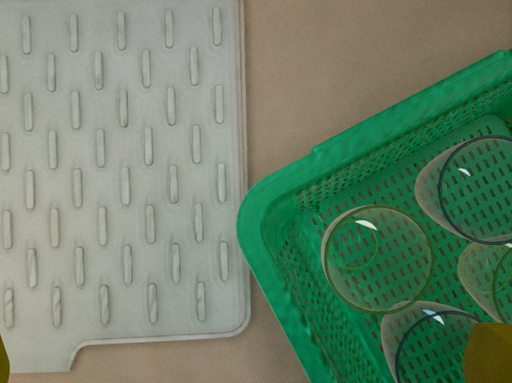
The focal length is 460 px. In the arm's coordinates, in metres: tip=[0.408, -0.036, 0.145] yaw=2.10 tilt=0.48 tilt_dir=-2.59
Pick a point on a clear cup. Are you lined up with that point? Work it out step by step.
Clear cup: pixel (386, 243)
Spot straight below the gripper: (246, 238)
Error right in the image ≈ 0.112 m
Error up in the image ≈ -0.013 m
Image right, in the arm's axes = (cos(yaw), sin(yaw)) = (cos(2.10), sin(2.10)) = (-0.505, 0.863)
Image up, in the arm's axes = (-sin(yaw), cos(yaw)) = (-0.863, -0.505)
Move = error right * image right + error up * image up = 0.112 * (-0.505, 0.863) + (-0.013) * (-0.863, -0.505) = (-0.045, 0.103) m
Goal = tip + move = (0.408, -0.036) + (-0.045, 0.103) = (0.363, 0.067) m
Length of the move = sqrt((-0.045)^2 + 0.103^2) = 0.112 m
Lined up (within 0.02 m)? 0.112 >= 0.02, so no
